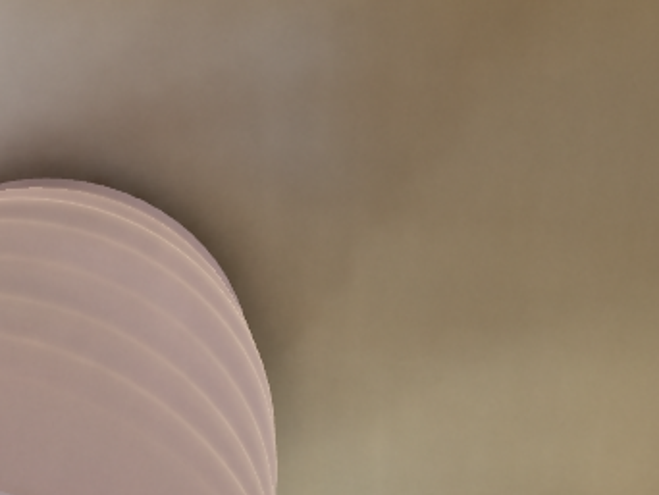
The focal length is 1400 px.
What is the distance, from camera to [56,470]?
0.119 m

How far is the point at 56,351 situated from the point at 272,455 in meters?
0.048

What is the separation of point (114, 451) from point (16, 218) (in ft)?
0.196

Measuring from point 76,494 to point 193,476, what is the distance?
0.068 ft

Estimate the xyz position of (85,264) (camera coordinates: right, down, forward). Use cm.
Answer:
(-3.0, 0.2, 17.0)

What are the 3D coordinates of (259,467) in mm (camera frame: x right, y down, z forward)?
(-9, 27, 168)

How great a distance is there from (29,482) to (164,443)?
24 mm

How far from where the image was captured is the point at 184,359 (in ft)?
0.535

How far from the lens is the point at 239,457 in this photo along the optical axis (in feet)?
0.514

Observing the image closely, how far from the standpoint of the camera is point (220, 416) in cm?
16.0

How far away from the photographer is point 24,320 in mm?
148

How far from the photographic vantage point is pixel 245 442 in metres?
0.166

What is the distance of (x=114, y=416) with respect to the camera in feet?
0.442

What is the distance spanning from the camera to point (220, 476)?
14.4 cm

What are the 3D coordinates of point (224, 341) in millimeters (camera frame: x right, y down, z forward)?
(-13, 12, 178)

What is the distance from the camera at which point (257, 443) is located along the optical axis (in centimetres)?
17.1
